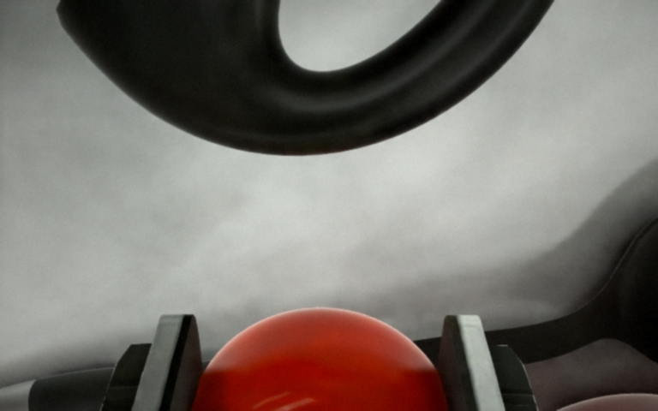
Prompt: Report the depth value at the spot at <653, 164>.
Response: Its depth is about 0.237 m.

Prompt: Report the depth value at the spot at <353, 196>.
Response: Its depth is about 0.234 m.

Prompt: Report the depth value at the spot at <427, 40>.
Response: Its depth is about 0.091 m.

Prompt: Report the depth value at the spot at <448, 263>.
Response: Its depth is about 0.245 m.

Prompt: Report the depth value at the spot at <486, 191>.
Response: Its depth is about 0.237 m.

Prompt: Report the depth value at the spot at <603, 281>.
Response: Its depth is about 0.252 m.

